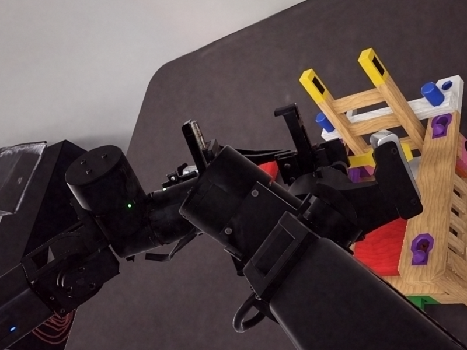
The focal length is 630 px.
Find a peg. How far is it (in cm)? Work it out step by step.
Location: (428, 89)
Opposite edges: (425, 84), (441, 104)
Span in pixels = sqrt((441 - 425)^2 + (104 - 84)^2) = 26 px
Physical span ≈ 2.8 cm
Distance from the camera = focal length * physical span / span in pixels = 630 * 2.8 / 26 = 67.8 cm
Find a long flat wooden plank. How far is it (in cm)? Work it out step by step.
Location: (440, 165)
Opposite edges: (416, 177), (453, 184)
Span in pixels = sqrt((453 - 416)^2 + (184 - 177)^2) = 38 px
Physical span ≈ 4.1 cm
Distance from the camera = focal length * physical span / span in pixels = 630 * 4.1 / 38 = 68.0 cm
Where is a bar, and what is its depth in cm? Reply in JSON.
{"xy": [420, 109], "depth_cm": 69.5}
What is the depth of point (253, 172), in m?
0.441
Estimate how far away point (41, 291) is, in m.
0.616
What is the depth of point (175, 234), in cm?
63.8
